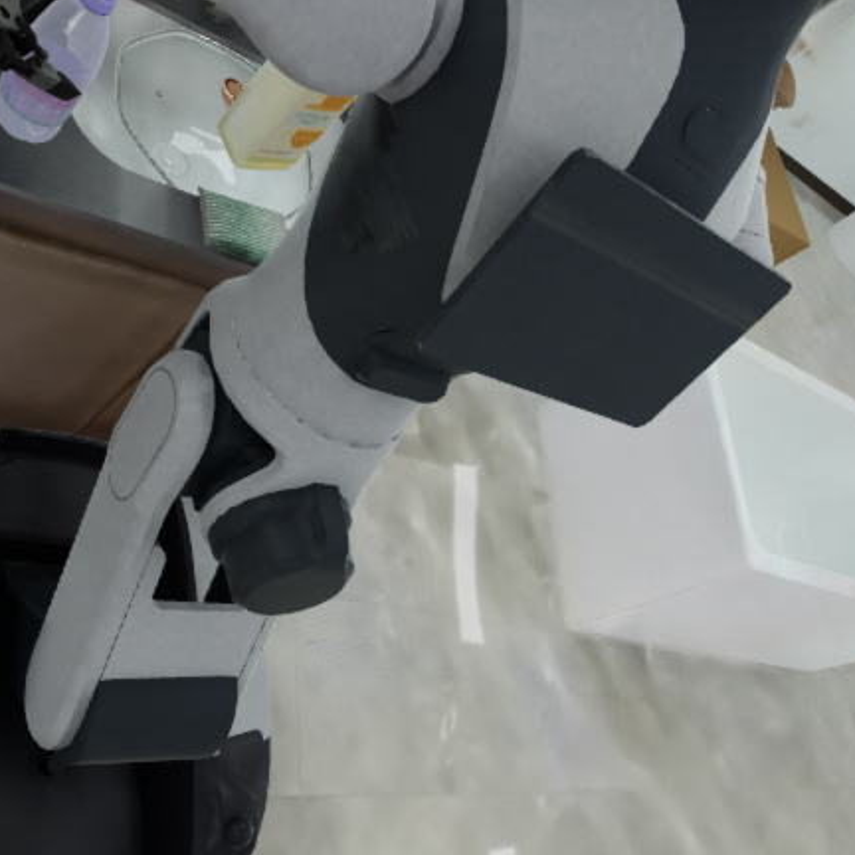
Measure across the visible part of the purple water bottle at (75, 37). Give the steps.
Physical size ~ 6.8 cm
Opposite edges: (51, 65), (96, 13)
Apparent size = sqrt((96 - 51)**2 + (65 - 13)**2) = 69 px
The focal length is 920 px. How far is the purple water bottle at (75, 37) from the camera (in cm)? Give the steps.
Distance from the camera = focal length * physical size / apparent size = 920 * 6.8 / 69 = 90.7 cm
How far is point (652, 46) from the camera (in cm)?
60.7
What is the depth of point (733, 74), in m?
0.634
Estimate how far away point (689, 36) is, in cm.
61.0
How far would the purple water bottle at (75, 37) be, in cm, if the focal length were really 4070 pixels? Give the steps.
Distance from the camera = focal length * physical size / apparent size = 4070 * 6.8 / 69 = 401.1 cm
